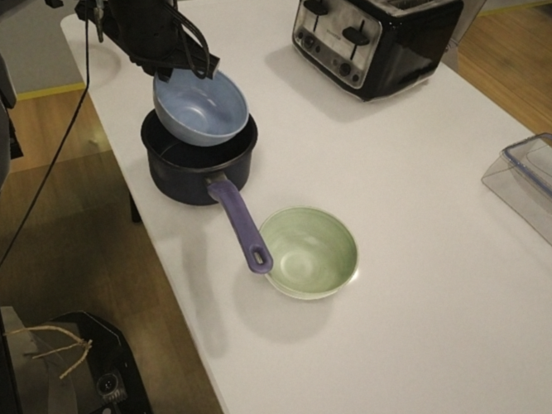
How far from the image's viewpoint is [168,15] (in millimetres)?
347

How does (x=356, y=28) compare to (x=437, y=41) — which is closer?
(x=356, y=28)

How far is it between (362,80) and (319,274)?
0.418 m

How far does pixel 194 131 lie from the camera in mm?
464

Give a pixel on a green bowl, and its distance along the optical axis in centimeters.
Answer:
(298, 233), 54.8 centimeters

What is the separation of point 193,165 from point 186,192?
0.084 metres

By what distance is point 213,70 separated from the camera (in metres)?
0.410

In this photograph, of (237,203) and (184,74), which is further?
(184,74)

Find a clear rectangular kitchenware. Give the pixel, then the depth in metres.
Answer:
(547, 170), 0.613 metres

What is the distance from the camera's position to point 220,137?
0.481 metres

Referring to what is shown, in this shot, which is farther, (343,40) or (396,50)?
(343,40)

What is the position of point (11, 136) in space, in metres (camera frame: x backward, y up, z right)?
(-0.647, 0.122, -0.458)

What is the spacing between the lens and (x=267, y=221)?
0.505 meters

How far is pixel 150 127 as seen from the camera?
0.562 metres

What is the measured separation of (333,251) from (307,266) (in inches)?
1.67

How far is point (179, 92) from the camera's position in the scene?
54.5cm

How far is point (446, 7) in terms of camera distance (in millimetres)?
723

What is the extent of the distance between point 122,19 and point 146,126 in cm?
22.1

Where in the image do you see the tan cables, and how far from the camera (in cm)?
(84, 345), 50.2 cm

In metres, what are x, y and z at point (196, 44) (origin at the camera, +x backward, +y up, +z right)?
(-0.411, 0.175, -0.086)
